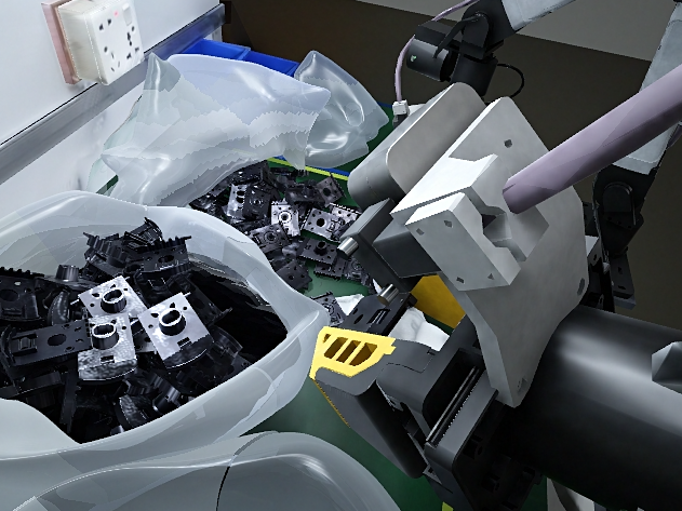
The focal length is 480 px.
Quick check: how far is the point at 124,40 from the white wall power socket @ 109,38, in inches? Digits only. 1.2
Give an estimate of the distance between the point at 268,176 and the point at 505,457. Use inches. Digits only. 24.3
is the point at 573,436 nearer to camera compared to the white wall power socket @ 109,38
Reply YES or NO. YES
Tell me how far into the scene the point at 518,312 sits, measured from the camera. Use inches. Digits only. 4.9
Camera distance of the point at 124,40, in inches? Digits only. 23.9
